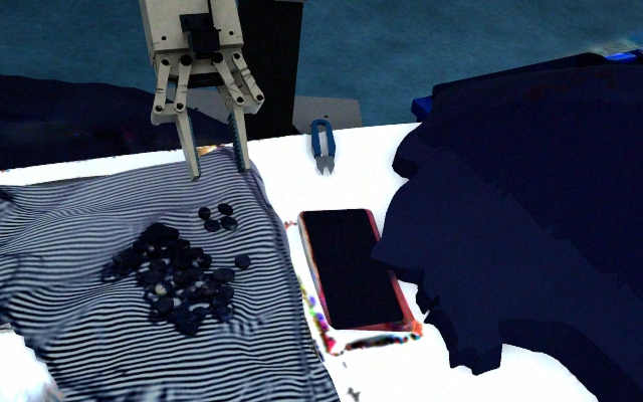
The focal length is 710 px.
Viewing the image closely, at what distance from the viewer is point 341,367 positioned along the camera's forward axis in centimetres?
56.1

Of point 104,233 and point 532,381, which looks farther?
point 104,233

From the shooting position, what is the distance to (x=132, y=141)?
2.737ft

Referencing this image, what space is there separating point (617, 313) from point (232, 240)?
0.336 m

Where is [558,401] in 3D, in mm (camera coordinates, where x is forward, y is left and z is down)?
(556, -187, 158)

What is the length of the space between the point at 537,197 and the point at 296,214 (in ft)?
0.764

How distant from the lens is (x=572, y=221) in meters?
0.649

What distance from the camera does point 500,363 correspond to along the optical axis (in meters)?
0.580

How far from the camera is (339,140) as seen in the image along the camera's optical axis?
81.1 centimetres

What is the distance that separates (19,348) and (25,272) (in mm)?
85

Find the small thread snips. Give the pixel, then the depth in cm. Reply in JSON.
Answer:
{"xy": [316, 156], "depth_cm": 77.4}

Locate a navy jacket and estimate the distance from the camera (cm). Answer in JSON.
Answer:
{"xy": [484, 276], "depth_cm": 62.2}

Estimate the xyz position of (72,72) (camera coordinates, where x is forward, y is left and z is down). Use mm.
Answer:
(2364, 833, -429)

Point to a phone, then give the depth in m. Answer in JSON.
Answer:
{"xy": [342, 298], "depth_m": 0.604}

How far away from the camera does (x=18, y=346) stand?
0.493 metres

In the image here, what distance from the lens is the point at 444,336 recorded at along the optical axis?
0.593 meters

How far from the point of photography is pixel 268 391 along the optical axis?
0.524 metres

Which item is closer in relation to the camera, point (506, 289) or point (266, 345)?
point (266, 345)

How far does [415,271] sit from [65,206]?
0.327 metres

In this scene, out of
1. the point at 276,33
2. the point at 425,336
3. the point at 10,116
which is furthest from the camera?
the point at 276,33
